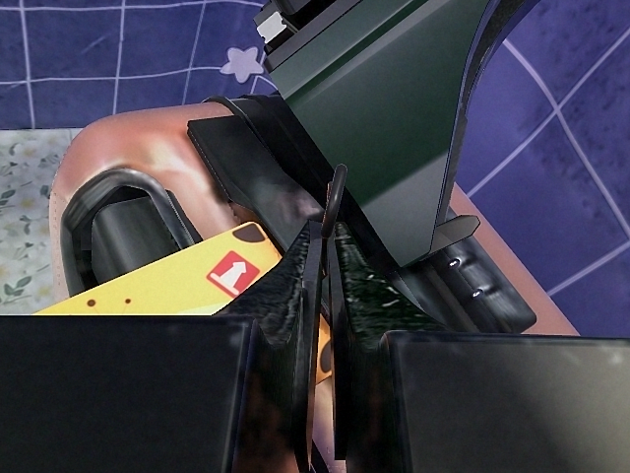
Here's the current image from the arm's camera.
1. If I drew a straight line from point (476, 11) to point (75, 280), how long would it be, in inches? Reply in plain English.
distance from point (476, 11) to point (75, 280) is roughly 7.4in
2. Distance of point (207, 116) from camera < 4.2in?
No
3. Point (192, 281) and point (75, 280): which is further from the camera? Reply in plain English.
Between point (75, 280) and point (192, 281), the one that lies farther from the camera is point (75, 280).
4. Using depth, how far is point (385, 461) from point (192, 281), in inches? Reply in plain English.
The distance of point (385, 461) from point (192, 281) is about 5.5in.
